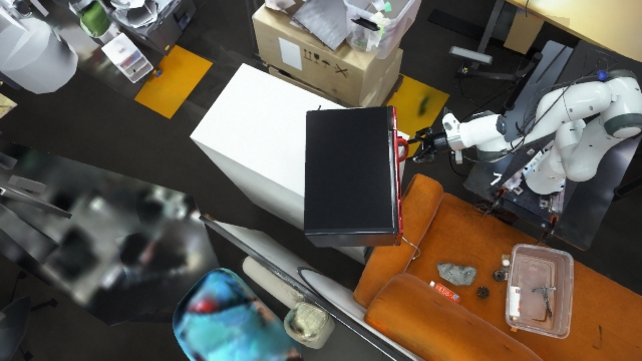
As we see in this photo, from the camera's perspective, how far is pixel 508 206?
6.185 feet

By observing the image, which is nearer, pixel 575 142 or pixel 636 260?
pixel 575 142

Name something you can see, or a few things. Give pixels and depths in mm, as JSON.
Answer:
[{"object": "clear plastic bin", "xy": [526, 274], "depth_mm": 2042}, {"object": "black box", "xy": [344, 208], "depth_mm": 1361}]

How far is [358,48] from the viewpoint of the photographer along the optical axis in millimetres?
2186

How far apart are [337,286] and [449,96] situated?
1.63 metres

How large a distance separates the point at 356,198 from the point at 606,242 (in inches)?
78.95

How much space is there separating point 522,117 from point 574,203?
486mm

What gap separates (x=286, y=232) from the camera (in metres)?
2.75

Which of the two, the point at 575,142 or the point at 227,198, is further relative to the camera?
the point at 227,198

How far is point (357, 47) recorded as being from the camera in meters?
2.19

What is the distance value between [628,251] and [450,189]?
109.8 cm

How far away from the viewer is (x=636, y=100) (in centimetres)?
117.8

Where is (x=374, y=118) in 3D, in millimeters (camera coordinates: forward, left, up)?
(1449, -195, 225)

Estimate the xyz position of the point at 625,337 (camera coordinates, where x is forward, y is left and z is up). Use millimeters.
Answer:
(1895, -1450, -747)

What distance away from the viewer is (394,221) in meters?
1.33

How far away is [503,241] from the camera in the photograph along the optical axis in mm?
2122

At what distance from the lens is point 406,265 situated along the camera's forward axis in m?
2.08

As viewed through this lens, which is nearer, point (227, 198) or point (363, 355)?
point (363, 355)
